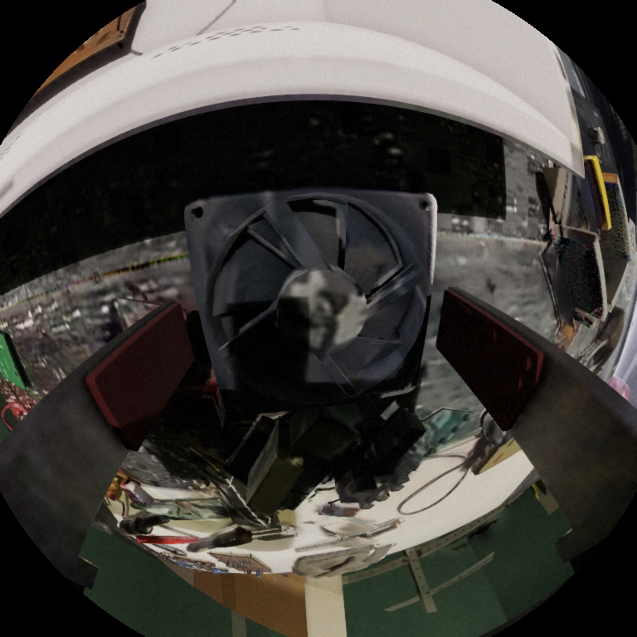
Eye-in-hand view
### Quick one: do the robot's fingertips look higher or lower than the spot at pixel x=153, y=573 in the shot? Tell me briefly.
In the shot, the robot's fingertips appear higher than the spot at pixel x=153, y=573.

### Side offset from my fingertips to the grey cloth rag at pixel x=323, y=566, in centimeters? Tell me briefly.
Roughly 0.9 centimeters right.

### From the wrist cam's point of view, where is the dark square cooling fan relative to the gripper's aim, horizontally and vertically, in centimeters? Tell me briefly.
Just 0.2 centimeters right and 0.3 centimeters up.

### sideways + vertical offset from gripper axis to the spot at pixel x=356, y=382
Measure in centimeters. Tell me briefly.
I'd say 1.9 centimeters right and 3.4 centimeters down.

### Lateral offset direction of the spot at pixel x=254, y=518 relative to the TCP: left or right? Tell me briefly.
That's left.

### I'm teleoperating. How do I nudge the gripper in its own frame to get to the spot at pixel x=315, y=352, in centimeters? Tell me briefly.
About 0.1 centimeters right, 1.3 centimeters down and 0.6 centimeters forward.

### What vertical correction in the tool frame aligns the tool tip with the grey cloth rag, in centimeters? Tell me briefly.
40.4 centimeters down relative to the gripper axis.

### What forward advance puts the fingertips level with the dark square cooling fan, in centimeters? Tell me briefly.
The dark square cooling fan is 0.6 centimeters ahead.

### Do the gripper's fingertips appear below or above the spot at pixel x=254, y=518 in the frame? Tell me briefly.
The gripper's fingertips appear above the spot at pixel x=254, y=518 in the frame.

